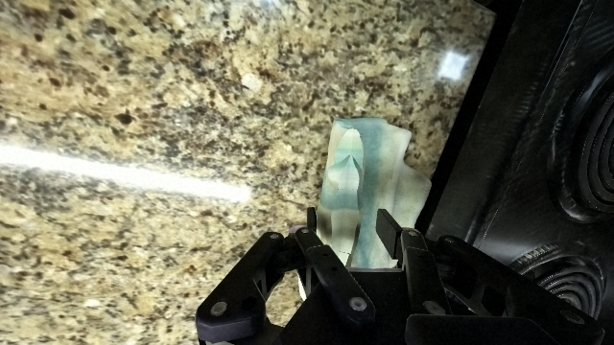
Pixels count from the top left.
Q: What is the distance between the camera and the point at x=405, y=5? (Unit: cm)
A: Roughly 17.2 cm.
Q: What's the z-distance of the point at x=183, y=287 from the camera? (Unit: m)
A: I'd say 0.201 m.
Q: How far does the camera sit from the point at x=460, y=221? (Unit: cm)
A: The depth is 18.7 cm.
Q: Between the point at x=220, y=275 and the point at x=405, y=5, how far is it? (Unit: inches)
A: Straight line: 12.4 in.
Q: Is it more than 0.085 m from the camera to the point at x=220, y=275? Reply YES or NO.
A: YES
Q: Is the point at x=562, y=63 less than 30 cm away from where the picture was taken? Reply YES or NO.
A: YES
